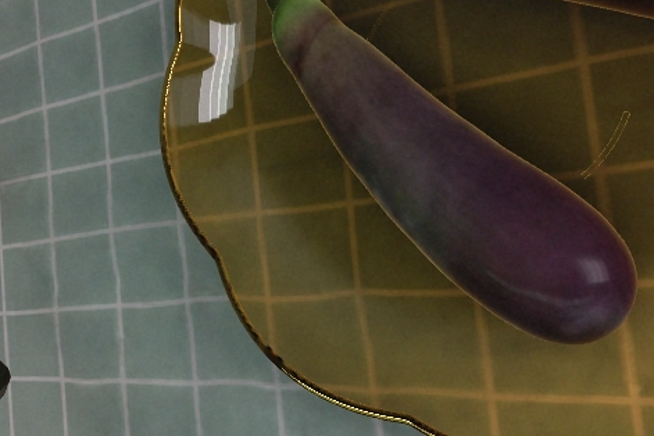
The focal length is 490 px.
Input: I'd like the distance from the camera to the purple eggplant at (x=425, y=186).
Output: Approx. 14.6 cm.
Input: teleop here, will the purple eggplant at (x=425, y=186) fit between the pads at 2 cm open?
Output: No.
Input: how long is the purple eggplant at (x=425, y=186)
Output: Approx. 13.4 cm.
